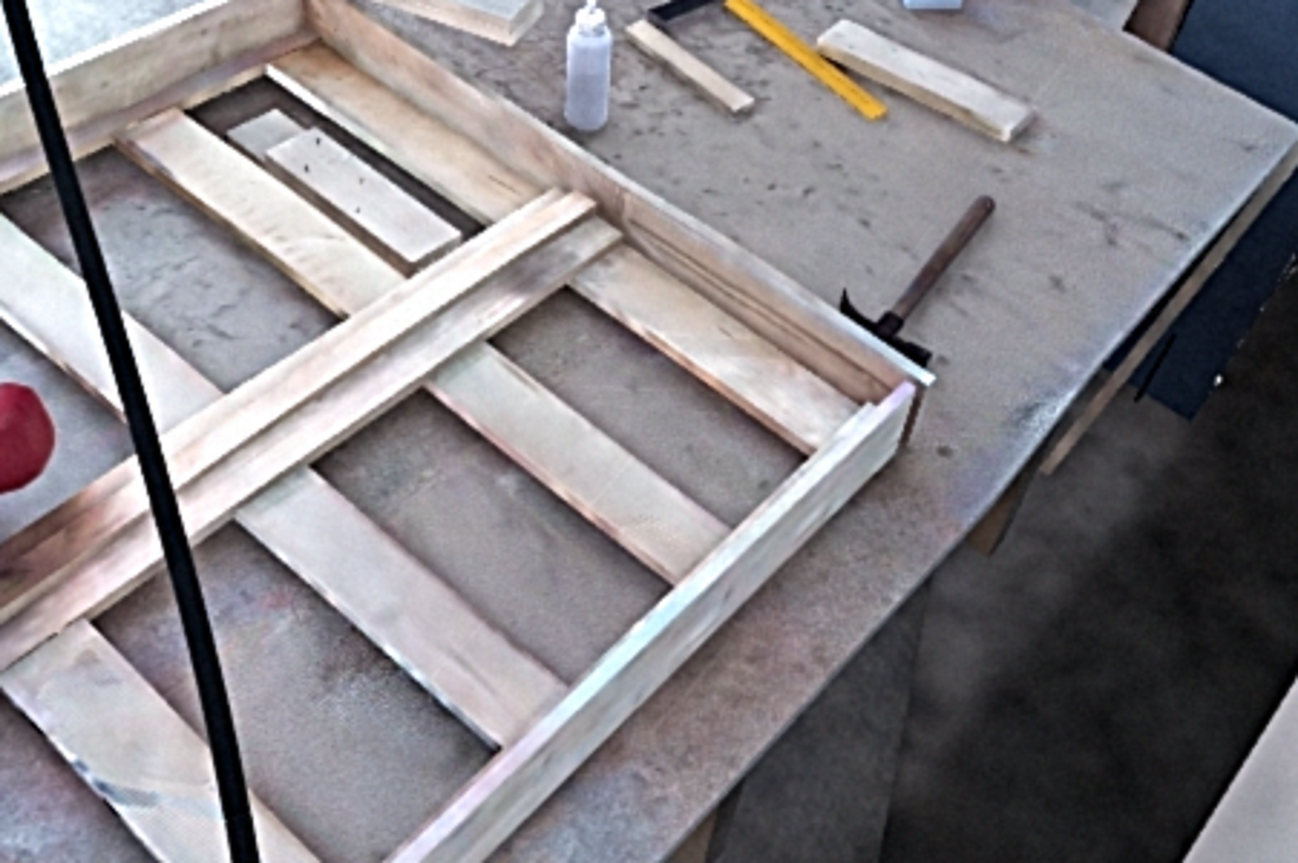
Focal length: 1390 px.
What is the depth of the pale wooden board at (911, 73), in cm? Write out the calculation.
Physical span ≈ 32.4 cm
Opposite edges: (826, 34), (1025, 126)
Span in the image = √((1025 - 826)² + (126 - 34)²) = 219 px
Distance from the camera = focal length · physical span / span in the image = 1390 · 32.4 / 219 = 205.6 cm
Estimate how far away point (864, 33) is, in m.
2.082
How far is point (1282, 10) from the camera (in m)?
2.285
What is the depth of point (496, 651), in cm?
128.0
